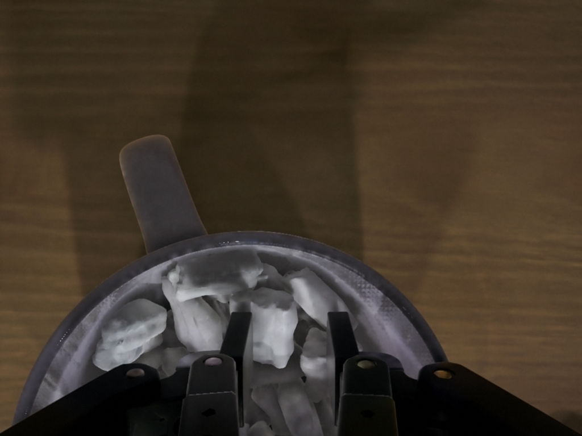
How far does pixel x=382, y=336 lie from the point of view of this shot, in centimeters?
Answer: approximately 19.4 centimeters
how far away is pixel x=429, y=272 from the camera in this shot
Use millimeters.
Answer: approximately 239 millimeters
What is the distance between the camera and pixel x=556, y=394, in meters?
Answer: approximately 0.245 meters
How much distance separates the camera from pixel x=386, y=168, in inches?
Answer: approximately 9.3 inches
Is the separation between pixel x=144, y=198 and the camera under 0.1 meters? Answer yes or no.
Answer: no
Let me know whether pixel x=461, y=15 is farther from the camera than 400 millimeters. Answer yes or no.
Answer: no
